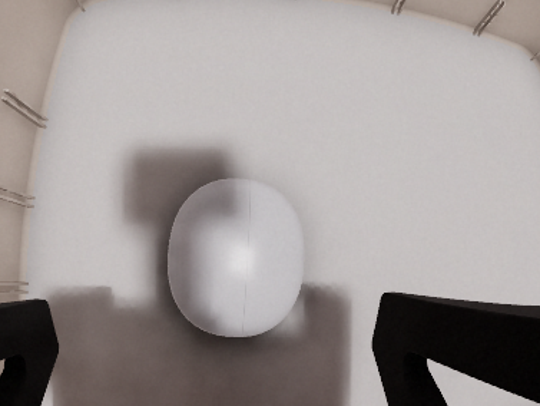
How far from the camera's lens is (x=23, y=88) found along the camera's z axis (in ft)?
0.375

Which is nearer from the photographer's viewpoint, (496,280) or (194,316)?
(194,316)

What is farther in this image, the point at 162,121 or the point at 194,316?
the point at 162,121

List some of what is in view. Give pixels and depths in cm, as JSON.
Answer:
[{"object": "white oval earbud case", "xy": [219, 235], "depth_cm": 10.9}]

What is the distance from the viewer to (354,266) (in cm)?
13.7

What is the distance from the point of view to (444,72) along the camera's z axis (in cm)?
16.3

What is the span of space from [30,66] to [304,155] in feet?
0.424

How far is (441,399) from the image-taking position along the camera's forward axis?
5.1cm

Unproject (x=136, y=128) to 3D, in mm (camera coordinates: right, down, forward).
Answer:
(-57, -33, 137)

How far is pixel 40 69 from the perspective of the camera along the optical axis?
4.94 inches

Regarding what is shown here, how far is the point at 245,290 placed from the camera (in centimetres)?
10.6

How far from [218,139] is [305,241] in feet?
0.181

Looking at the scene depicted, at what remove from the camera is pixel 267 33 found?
15.4cm

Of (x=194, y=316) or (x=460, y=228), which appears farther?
(x=460, y=228)

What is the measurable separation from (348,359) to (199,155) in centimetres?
10.5

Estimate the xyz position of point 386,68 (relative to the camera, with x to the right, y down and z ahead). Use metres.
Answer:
(0.060, -0.067, 0.158)

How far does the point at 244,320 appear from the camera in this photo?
10.7 centimetres

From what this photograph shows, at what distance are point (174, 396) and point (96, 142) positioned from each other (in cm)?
11.3
